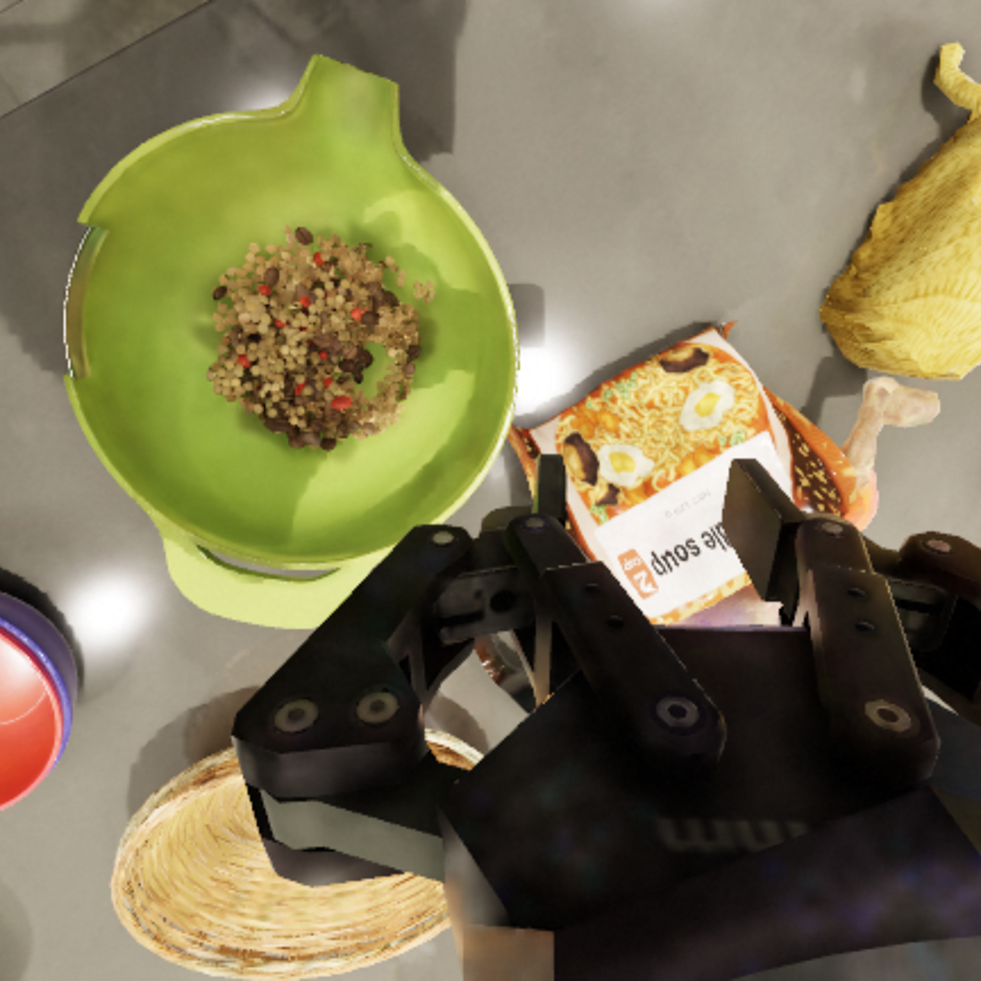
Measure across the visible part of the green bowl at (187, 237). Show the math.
Physical size ≈ 19.3 cm
Edge pixels: (100, 459), (485, 239)
Apparent size = √((485 − 100)² + (459 − 239)²) = 443 px
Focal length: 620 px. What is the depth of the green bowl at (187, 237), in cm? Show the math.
Distance = focal length × physical size ÷ apparent size = 620 × 19.3 ÷ 443 = 27.0 cm
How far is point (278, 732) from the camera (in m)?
0.08
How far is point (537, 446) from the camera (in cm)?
34.8
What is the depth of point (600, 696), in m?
0.08
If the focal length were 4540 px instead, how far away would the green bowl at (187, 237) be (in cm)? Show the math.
Distance = focal length × physical size ÷ apparent size = 4540 × 19.3 ÷ 443 = 197.8 cm
